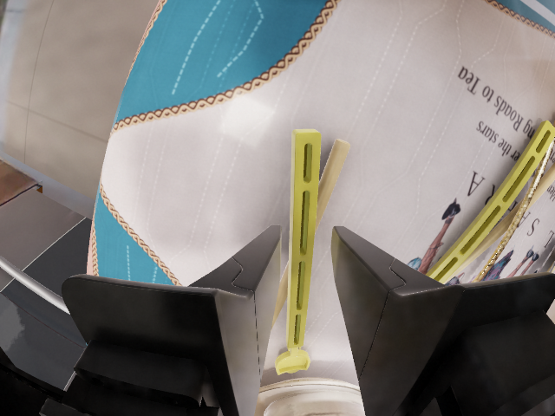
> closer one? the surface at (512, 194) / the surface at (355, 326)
the surface at (355, 326)
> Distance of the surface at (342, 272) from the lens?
89 mm
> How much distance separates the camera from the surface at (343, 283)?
88 mm
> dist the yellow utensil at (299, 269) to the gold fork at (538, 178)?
139 mm
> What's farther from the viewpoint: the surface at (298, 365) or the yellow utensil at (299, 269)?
the surface at (298, 365)
